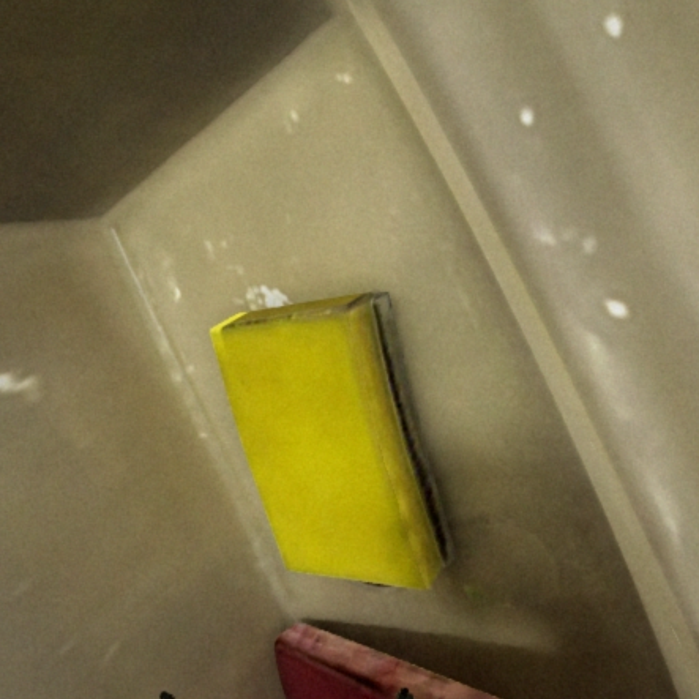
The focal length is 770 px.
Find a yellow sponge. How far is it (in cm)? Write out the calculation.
Position in the image: (324, 502)
Opposite edges: (296, 303), (369, 581)
Size in pixels = √((369 − 296)² + (581 − 303)²) = 287 px
Actual size ≈ 12.1 cm
Depth = focal length × actual size ÷ size in pixels = 770 × 12.1 ÷ 287 = 32.5 cm
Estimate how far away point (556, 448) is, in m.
0.28
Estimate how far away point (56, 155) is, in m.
0.29
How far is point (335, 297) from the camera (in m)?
0.32
